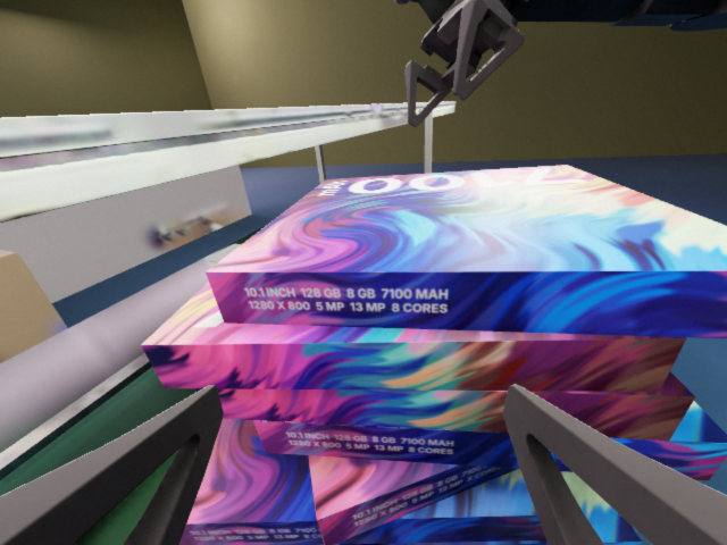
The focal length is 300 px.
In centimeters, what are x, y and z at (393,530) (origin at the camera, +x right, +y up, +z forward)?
(2.2, -18.6, 21.8)

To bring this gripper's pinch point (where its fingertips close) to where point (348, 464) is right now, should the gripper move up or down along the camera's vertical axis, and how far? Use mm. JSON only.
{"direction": "down", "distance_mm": 90}

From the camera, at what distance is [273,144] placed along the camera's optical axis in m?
0.40

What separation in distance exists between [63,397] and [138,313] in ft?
1.01

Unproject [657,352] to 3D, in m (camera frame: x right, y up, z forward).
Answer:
(0.144, -0.039, 0.148)

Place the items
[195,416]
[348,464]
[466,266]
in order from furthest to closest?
1. [348,464]
2. [466,266]
3. [195,416]

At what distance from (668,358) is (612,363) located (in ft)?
0.08

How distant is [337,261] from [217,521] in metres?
0.21

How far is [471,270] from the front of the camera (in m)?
0.15

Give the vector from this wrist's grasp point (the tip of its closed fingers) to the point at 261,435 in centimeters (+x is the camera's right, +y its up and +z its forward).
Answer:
(-7.2, -7.1, 10.8)

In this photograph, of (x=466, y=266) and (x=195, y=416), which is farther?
(x=466, y=266)

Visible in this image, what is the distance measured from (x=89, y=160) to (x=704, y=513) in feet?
1.10

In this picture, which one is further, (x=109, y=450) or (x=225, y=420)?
(x=225, y=420)

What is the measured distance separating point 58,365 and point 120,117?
0.80m

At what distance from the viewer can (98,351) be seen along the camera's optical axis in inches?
29.85

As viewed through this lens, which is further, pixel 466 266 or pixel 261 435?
pixel 261 435

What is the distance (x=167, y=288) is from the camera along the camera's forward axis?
1.03 m

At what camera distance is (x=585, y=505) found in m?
0.24

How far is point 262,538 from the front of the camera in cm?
22.7

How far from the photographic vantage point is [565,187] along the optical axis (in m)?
0.26

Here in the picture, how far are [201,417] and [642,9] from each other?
599mm

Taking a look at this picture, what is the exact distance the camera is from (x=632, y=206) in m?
0.21

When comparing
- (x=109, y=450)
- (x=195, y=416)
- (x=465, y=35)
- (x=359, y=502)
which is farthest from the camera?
(x=465, y=35)

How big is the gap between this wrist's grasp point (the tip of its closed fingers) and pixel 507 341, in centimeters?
8.7

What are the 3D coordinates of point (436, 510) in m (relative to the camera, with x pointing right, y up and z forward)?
(0.052, -0.167, 0.213)

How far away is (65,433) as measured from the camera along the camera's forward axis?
56.8 cm

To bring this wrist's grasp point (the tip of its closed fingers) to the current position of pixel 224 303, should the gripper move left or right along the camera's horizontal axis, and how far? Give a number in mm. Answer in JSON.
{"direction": "left", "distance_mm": 83}
